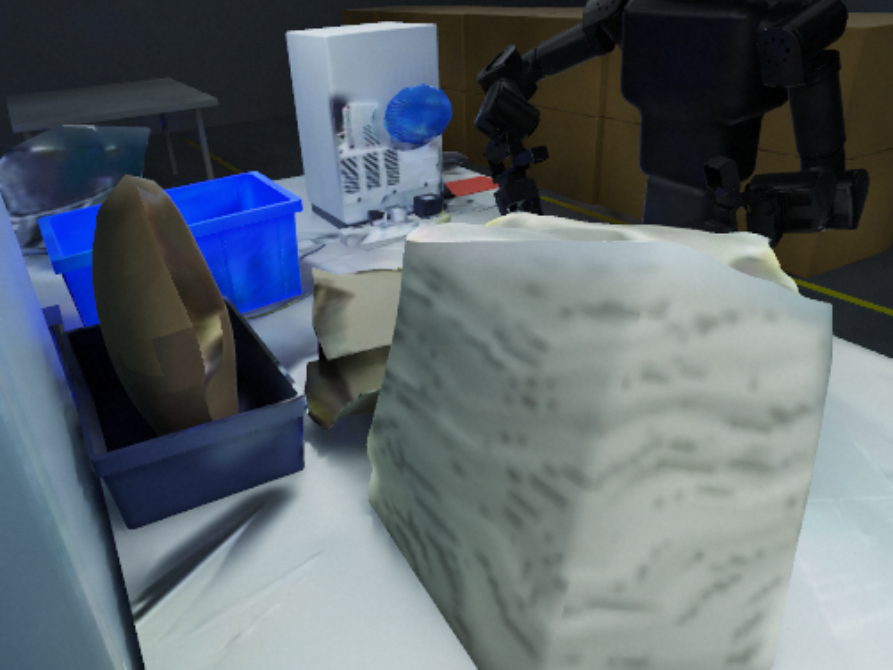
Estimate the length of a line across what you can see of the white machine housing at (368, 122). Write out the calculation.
Physical size ~ 41.6 cm
Edge pixels: (299, 132), (452, 112)
Size in the image = sqrt((452 - 299)**2 + (132 - 112)**2) = 154 px
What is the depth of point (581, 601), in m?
0.59
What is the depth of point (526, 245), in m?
0.60
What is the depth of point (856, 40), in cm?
261.1
